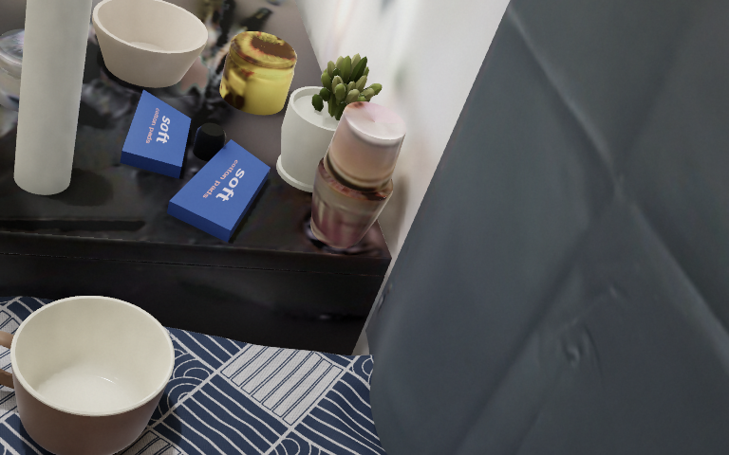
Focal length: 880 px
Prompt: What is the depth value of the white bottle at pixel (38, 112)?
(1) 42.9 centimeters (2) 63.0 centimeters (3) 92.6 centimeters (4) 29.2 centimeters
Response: (2)

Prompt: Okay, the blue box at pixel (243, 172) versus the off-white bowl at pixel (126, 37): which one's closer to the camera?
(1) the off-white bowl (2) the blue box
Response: (2)

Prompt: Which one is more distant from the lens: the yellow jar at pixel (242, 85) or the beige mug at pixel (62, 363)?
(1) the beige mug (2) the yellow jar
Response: (2)

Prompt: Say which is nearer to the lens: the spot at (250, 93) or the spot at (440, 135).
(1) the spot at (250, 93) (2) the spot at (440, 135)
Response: (2)

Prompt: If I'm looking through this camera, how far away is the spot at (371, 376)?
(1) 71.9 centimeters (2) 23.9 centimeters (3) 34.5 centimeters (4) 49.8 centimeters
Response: (1)

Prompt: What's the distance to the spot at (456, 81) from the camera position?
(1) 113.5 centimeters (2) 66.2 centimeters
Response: (2)

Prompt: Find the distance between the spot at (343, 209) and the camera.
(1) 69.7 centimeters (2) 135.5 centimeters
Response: (1)

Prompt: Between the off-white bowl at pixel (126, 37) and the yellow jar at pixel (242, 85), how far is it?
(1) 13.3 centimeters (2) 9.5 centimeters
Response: (1)

